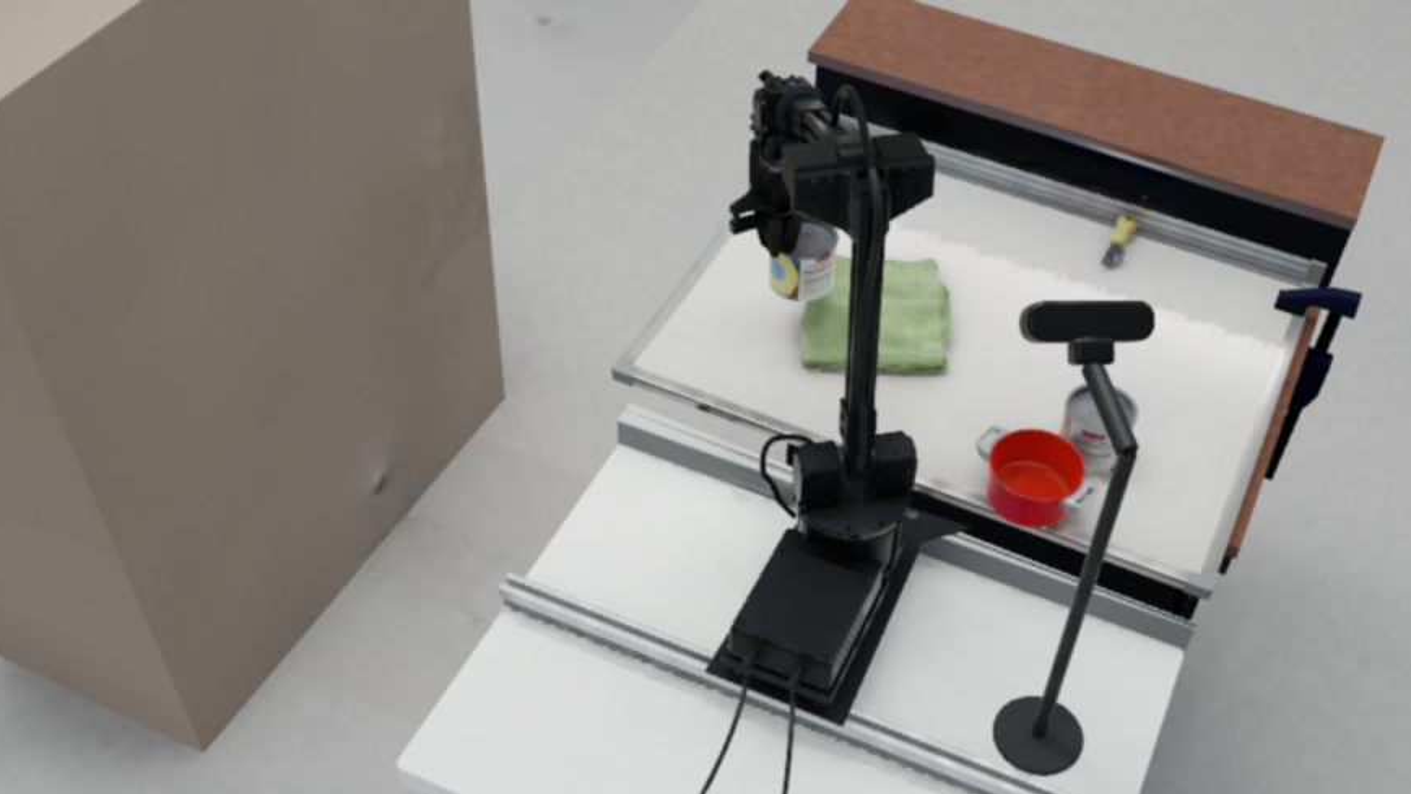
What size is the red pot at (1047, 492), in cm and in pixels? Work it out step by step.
True size ~ 9.4 cm
Edges: (1012, 431), (1057, 521)
Size in the image = sqrt((1057 - 1012)**2 + (521 - 431)**2) = 101 px
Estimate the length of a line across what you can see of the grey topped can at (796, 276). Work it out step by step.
True size ~ 6.4 cm
Edges: (768, 280), (833, 273)
Size in the image = sqrt((833 - 768)**2 + (280 - 273)**2) = 65 px
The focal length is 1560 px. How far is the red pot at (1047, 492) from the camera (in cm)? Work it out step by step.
Distance = focal length * true size / size in the image = 1560 * 9.4 / 101 = 145.2 cm
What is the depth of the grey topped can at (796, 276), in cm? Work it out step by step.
Distance = focal length * true size / size in the image = 1560 * 6.4 / 65 = 153.6 cm
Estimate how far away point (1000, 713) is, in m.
1.317
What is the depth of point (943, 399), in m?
1.537
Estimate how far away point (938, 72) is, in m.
1.740
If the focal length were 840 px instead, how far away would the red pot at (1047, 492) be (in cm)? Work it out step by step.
Distance = focal length * true size / size in the image = 840 * 9.4 / 101 = 78.2 cm
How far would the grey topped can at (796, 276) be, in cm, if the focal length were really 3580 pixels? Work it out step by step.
Distance = focal length * true size / size in the image = 3580 * 6.4 / 65 = 352.5 cm
